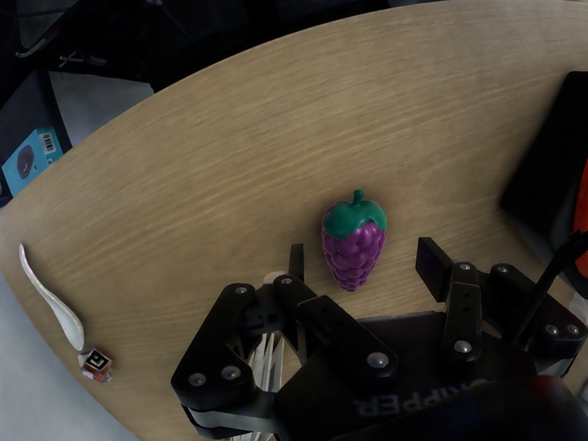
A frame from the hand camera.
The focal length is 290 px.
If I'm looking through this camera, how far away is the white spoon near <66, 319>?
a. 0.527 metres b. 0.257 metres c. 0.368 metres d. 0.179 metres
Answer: b
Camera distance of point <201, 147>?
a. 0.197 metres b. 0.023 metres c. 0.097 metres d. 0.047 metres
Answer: a
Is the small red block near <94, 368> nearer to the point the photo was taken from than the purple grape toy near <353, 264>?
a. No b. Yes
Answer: a
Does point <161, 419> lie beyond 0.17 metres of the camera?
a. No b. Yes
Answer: b
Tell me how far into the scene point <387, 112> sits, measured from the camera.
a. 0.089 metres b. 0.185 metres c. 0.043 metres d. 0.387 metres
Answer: b
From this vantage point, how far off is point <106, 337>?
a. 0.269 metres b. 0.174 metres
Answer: a
